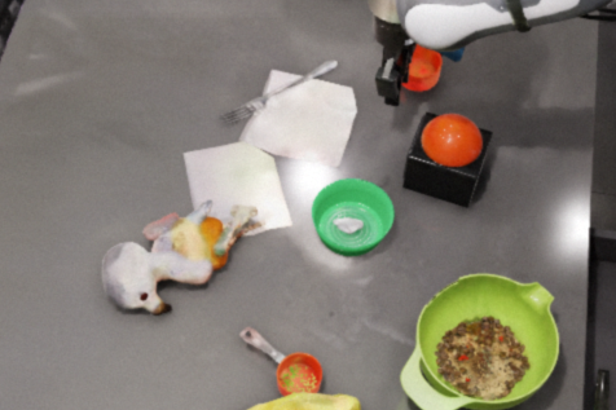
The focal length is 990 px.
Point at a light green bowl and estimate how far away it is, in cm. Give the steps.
Pixel: (539, 321)
Endpoints: (414, 349), (558, 335)
Span in the image = √((558 − 414)² + (349 − 335)²) = 145 px
Physical span ≈ 19.5 cm
Depth = focal length × physical span / span in the image = 990 × 19.5 / 145 = 133.1 cm
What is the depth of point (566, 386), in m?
1.36
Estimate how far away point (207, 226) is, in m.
1.41
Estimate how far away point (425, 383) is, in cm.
126.7
